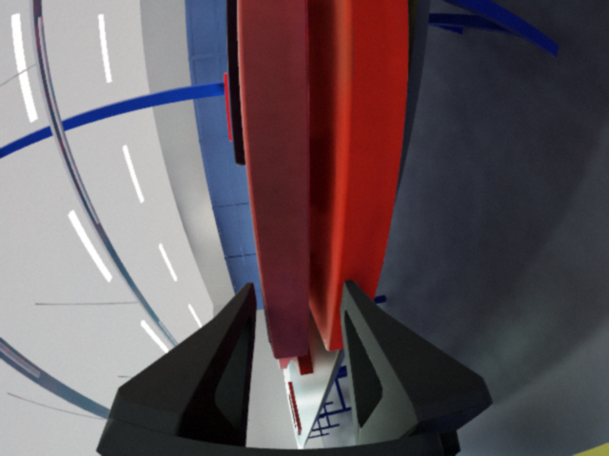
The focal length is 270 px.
Measured in the wrist cam image, the spot at pixel (231, 20)'s vertical distance from the end effector's aim line is 12.7 cm up.
Relative to the jaws and in their own frame, the spot at pixel (331, 13) is 1.2 cm right, 10.9 cm up and 0.8 cm forward.
The lateral correction needed for the spot at pixel (239, 161) is to the left.
Moving straight along its axis, the tool tip reaches the level of the spot at pixel (239, 161) after 7.9 cm.
To grasp the spot at pixel (231, 20), the jaws have to slide left.
The along-axis distance from the fingertips to the spot at pixel (231, 20) works out to 8.4 cm.
